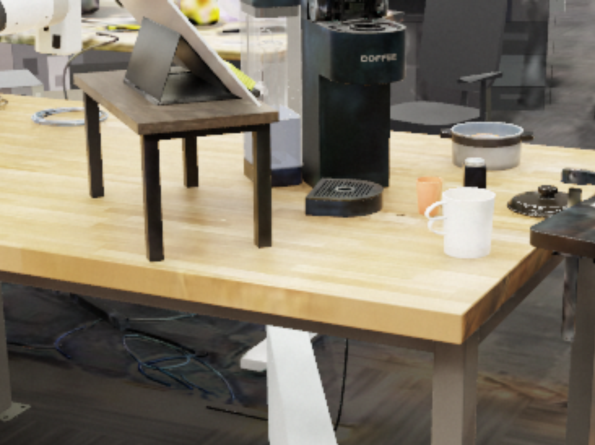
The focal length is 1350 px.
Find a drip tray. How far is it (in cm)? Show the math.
Position in the image: (319, 198)
Endpoints: (306, 198), (383, 198)
Size in pixels = 383 - 306 = 77 px
Real size: about 12.1 cm
Distance from the camera = focal length * real size / size in pixels = 1350 * 12.1 / 77 = 212.1 cm
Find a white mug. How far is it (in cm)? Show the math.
Position in the image: (460, 216)
Endpoints: (427, 223), (492, 223)
Size in pixels = 492 - 427 = 65 px
Real size: about 8.9 cm
Distance from the camera = focal length * real size / size in pixels = 1350 * 8.9 / 65 = 184.8 cm
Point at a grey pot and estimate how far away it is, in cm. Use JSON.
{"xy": [509, 143], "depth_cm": 230.8}
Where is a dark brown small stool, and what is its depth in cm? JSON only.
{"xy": [179, 125], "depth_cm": 180.4}
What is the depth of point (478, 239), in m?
1.854
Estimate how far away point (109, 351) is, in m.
3.531
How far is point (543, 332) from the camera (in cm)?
364.1
